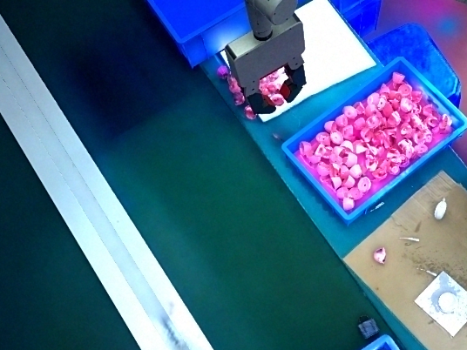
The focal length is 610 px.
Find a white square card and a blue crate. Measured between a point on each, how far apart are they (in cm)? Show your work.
White square card: at (430, 306), depth ~ 143.6 cm
Blue crate: at (429, 90), depth ~ 153.0 cm
Difference in the image plane ~ 53.5 cm
Depth difference = 153.0 - 143.6 = 9.4 cm
Distance = sqrt(difference in the image plane**2 + depth difference**2) = sqrt(53.5**2 + 9.4**2) = 54.3 cm
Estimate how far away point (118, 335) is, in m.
1.50
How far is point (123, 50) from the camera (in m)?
1.74
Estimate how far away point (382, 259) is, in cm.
145.5
